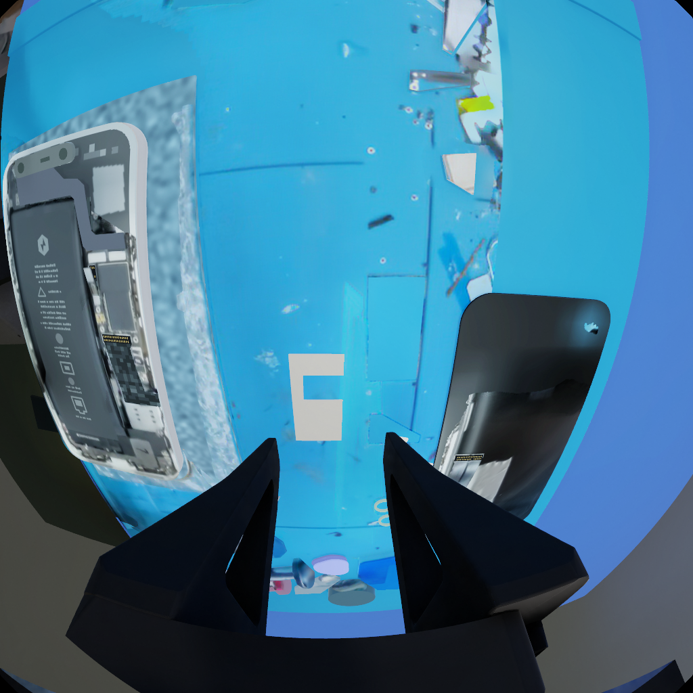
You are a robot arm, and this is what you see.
Query: hey which is further back, the round grey container @ (x=337, y=593) or the black phone screen @ (x=539, y=406)
A. the black phone screen
B. the round grey container
Result: B.
Query: Okay, the point at (x=348, y=41) versus the point at (x=436, y=351): which one's closer to the camera?
A. the point at (x=436, y=351)
B. the point at (x=348, y=41)
Result: B.
Query: the depth at the point at (x=401, y=426)?
A. 6.4 cm
B. 12.9 cm
C. 3.2 cm
D. 1.6 cm
Result: B.
